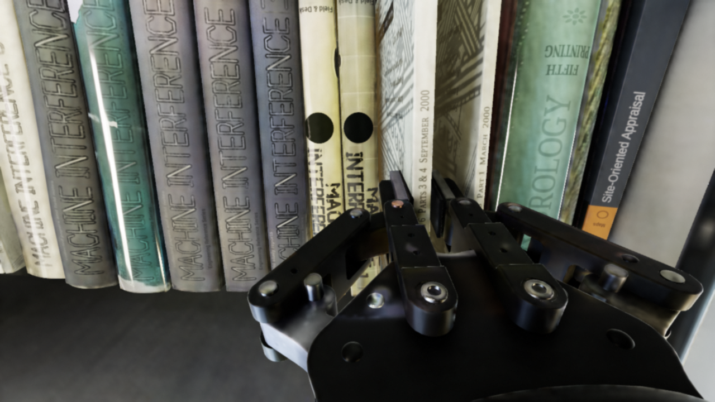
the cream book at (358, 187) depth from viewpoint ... 9in
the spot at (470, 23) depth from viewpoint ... 5in
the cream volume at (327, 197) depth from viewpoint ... 10in
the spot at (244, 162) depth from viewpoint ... 9in
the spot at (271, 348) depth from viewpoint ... 3in
